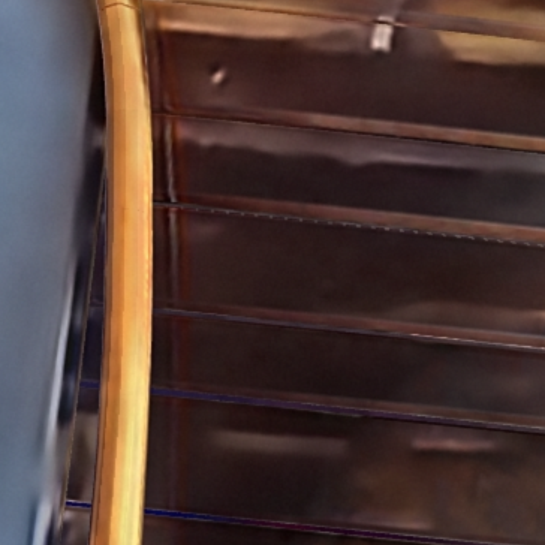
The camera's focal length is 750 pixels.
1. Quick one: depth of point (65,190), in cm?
27.1
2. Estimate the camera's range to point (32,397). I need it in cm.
25.9
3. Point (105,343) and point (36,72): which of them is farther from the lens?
point (36,72)
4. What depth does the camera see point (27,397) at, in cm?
25.9
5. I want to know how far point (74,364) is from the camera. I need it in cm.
26.1
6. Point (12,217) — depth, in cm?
26.9
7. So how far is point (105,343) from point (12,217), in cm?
6.4
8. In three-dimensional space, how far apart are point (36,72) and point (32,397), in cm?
11.7
